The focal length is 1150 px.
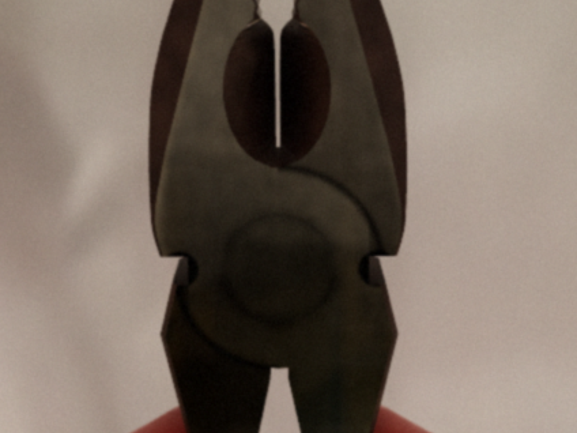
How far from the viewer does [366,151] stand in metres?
0.137

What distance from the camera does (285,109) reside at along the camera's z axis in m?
0.145

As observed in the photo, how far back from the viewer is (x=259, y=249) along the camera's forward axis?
14.0 centimetres

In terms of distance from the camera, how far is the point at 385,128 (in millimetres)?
137

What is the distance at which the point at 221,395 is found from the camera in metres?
0.145

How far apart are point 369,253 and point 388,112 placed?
0.017 meters

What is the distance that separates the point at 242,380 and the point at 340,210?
25mm

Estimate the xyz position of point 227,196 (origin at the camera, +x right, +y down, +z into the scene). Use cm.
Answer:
(-0.7, -0.2, 13.9)

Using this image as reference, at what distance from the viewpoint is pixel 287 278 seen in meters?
0.141

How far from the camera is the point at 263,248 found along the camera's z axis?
14.0 cm

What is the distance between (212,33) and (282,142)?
0.019 metres

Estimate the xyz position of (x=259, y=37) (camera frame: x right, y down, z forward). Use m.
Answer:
(-0.004, -0.022, 0.141)

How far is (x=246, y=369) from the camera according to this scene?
0.144 meters

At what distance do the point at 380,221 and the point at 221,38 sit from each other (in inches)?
1.15

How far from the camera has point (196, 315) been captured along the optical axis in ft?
0.467

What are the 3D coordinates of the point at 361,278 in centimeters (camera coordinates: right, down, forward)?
(0.9, 0.7, 14.1)

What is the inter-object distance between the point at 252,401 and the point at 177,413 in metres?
0.014

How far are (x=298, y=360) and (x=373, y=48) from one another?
0.039 meters
